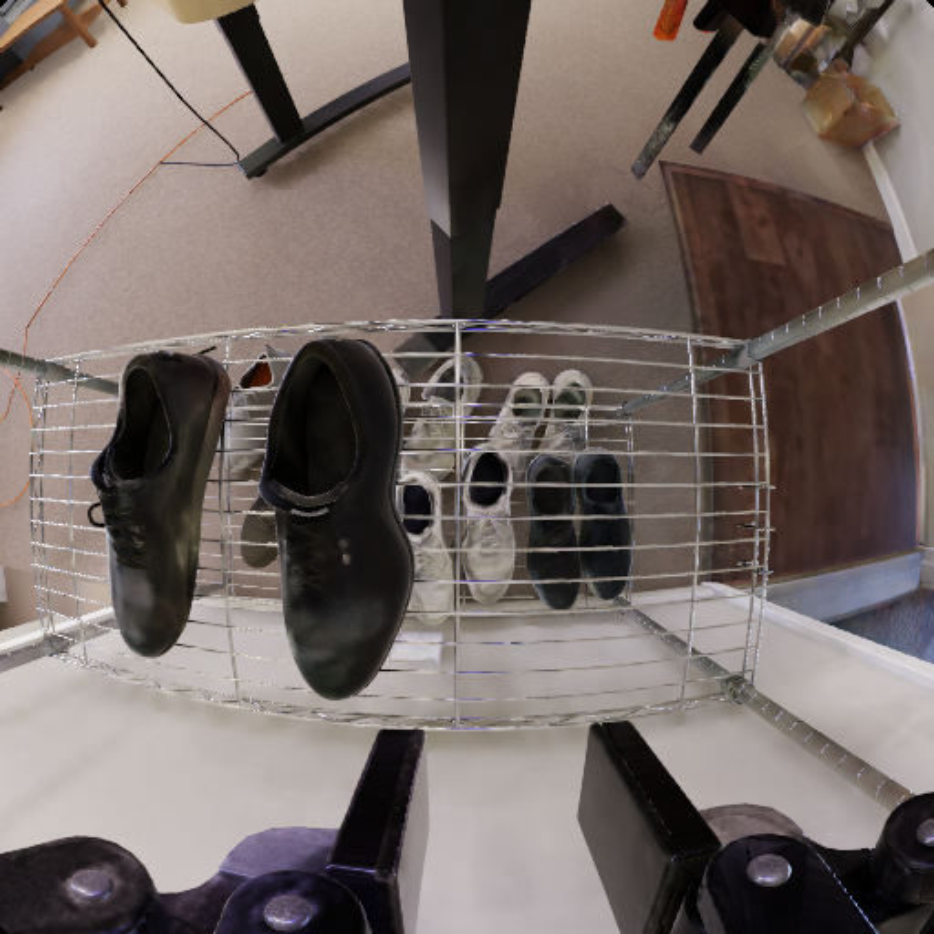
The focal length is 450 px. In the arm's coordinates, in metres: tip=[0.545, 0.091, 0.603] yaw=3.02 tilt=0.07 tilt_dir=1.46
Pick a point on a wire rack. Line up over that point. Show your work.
Wire rack: pixel (819, 320)
Where the gripper would land: (470, 514)
Offset right in the image ≈ 0.300 m
Offset up in the image ≈ 0.190 m
Image right, in the arm's axes = (cos(yaw), sin(yaw)) = (cos(3.02), sin(3.02)) = (-0.993, 0.121)
Image up, in the arm's axes = (-sin(yaw), cos(yaw)) = (-0.121, -0.993)
Move = offset right · image right + offset up · image up = 0.300 · (-0.993, 0.121) + 0.190 · (-0.121, -0.993) = (-0.321, -0.152) m
Target = tip + move = (0.545, 0.091) + (-0.321, -0.152) = (0.224, -0.061) m
Distance to move = √((-0.321)² + (-0.152)²) = 0.355 m
Lined up before the move (within 0.02 m)? 0.355 ≥ 0.02, so no
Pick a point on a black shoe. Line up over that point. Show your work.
Black shoe: pixel (327, 416)
Where the gripper would land: (470, 514)
Offset right in the image ≈ -0.125 m
Offset up in the image ≈ 0.109 m
Image right, in the arm's axes = (cos(yaw), sin(yaw)) = (cos(3.02), sin(3.02)) = (-0.993, 0.121)
Image up, in the arm's axes = (-sin(yaw), cos(yaw)) = (-0.121, -0.993)
Move = offset right · image right + offset up · image up = -0.125 · (-0.993, 0.121) + 0.109 · (-0.121, -0.993) = (0.111, -0.123) m
Target = tip + move = (0.545, 0.091) + (0.111, -0.123) = (0.656, -0.032) m
Distance to move = √(0.111² + (-0.123)²) = 0.166 m
Lined up before the move (within 0.02 m)? 0.166 ≥ 0.02, so no
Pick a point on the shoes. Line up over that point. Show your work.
Shoes: pixel (148, 444)
Where the gripper would land: (470, 514)
Offset right in the image ≈ -0.320 m
Offset up in the image ≈ 0.088 m
Image right, in the arm's axes = (cos(yaw), sin(yaw)) = (cos(3.02), sin(3.02)) = (-0.993, 0.121)
Image up, in the arm's axes = (-sin(yaw), cos(yaw)) = (-0.121, -0.993)
Move = offset right · image right + offset up · image up = -0.320 · (-0.993, 0.121) + 0.088 · (-0.121, -0.993) = (0.307, -0.126) m
Target = tip + move = (0.545, 0.091) + (0.307, -0.126) = (0.852, -0.035) m
Distance to move = √(0.307² + (-0.126)²) = 0.332 m
Lined up before the move (within 0.02 m)? 0.332 ≥ 0.02, so no
